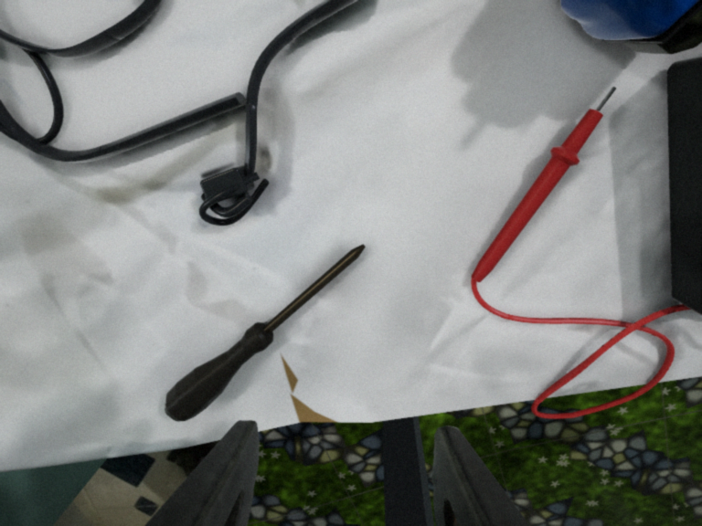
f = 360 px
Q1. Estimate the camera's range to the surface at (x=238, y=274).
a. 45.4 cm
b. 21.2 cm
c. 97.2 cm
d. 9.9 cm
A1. b

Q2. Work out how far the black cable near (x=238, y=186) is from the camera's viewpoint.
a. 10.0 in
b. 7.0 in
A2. b

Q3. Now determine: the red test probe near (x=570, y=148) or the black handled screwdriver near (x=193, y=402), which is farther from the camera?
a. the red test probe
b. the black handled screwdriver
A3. b

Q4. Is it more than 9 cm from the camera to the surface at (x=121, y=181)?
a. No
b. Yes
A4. b

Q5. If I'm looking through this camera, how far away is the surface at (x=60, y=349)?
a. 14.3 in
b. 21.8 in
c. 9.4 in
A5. c

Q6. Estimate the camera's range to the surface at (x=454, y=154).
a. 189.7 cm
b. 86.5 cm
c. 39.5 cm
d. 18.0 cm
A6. d

